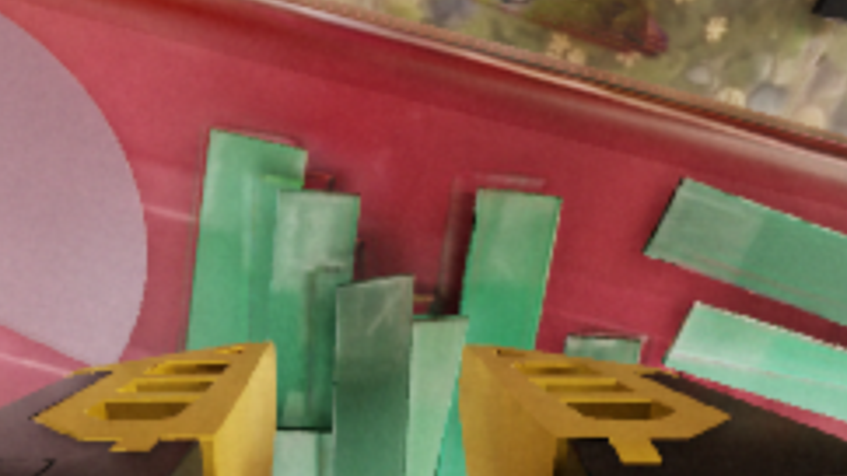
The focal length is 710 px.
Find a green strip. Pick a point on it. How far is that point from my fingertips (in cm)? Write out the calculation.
Where the fingertips would meet: pixel (368, 384), depth ≈ 12.8 cm
Green strip: pixel (376, 390), depth ≈ 13.4 cm
Ahead = object depth - fingertip depth = 13.4 - 12.8 = 0.6 cm
Right of the fingertips ≈ 0.2 cm
Down from the fingertips ≈ 0.3 cm
Distance = √(ahead² + right² + down²) = √(0.6² + 0.2² + 0.3²) = 0.7 cm
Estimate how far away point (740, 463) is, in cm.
6.1
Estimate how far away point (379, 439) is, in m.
0.138
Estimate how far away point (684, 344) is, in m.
0.144
